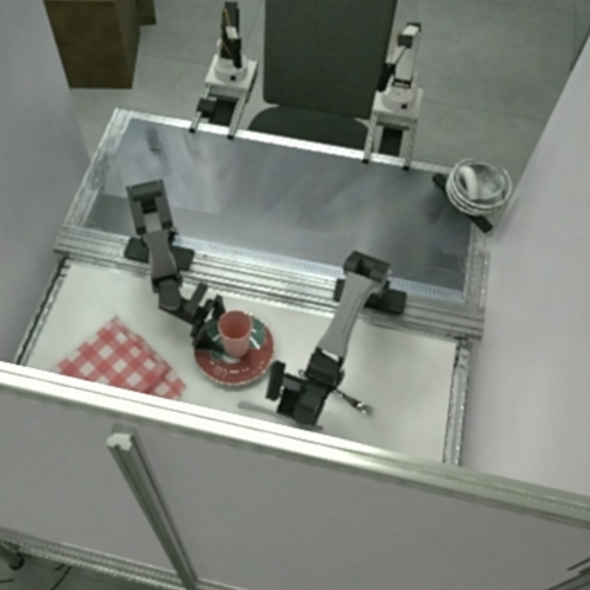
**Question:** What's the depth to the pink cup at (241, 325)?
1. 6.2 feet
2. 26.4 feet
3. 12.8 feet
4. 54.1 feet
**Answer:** 1

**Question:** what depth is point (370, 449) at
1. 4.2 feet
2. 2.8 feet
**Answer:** 2

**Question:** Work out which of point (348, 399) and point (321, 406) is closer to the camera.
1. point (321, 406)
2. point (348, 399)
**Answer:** 1

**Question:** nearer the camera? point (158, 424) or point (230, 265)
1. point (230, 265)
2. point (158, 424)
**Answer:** 2

